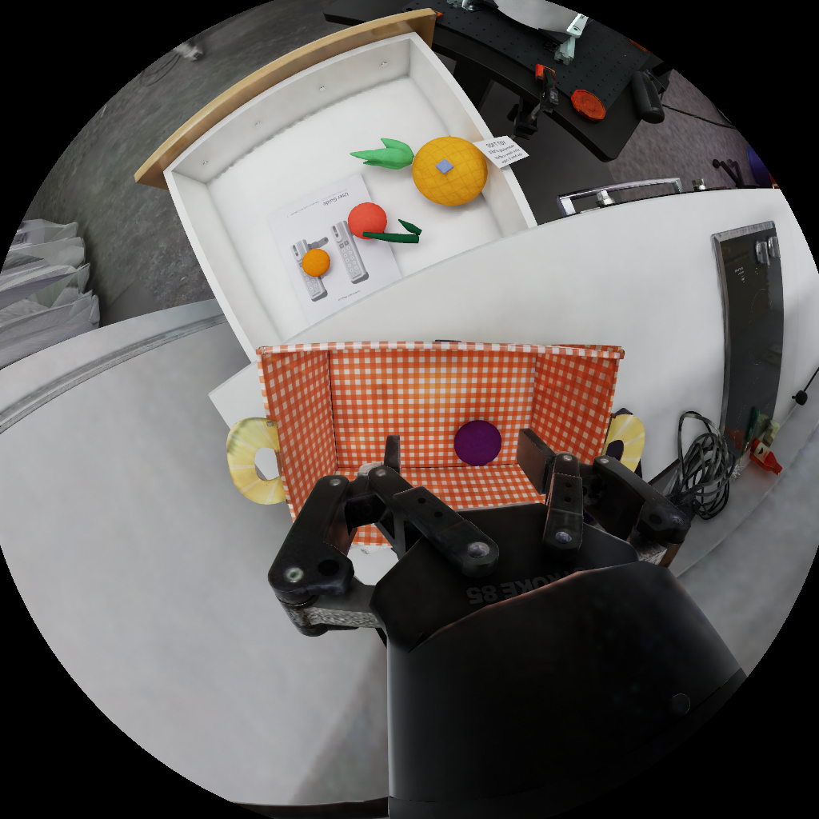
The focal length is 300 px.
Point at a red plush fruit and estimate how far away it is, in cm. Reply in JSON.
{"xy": [359, 218], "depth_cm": 31.3}
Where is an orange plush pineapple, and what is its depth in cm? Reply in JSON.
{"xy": [450, 165], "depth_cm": 25.6}
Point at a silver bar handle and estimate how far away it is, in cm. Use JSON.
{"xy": [565, 206], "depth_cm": 44.1}
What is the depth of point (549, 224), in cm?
22.5
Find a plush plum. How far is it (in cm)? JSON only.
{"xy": [469, 441], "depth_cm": 27.8}
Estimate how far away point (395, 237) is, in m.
0.321
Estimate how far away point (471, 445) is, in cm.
27.8
